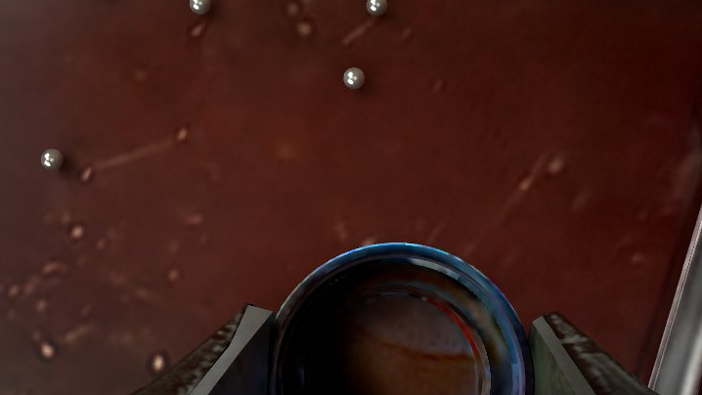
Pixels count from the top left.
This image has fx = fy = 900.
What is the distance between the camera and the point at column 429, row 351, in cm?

15.1 cm.

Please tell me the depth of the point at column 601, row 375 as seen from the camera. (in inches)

4.3 in.

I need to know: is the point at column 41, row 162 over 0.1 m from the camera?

Yes.

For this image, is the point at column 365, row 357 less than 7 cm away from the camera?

No.

